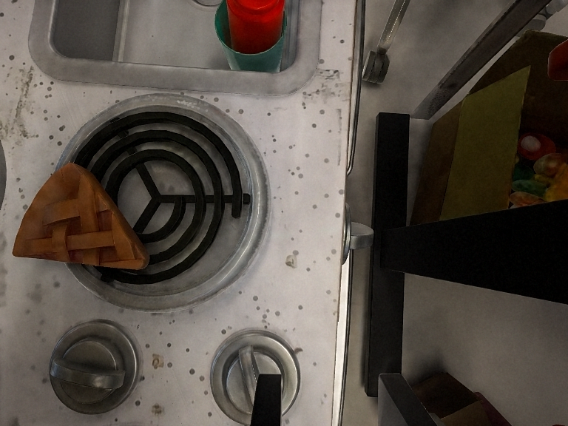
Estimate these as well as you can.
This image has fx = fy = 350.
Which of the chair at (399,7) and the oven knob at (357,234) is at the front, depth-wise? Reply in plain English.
The oven knob is closer.

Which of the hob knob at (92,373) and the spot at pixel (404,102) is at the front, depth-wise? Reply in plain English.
The hob knob at (92,373) is closer.

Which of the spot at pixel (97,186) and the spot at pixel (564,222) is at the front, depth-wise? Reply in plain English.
The spot at pixel (97,186) is closer.

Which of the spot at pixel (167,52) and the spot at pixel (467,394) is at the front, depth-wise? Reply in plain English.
The spot at pixel (167,52) is closer.

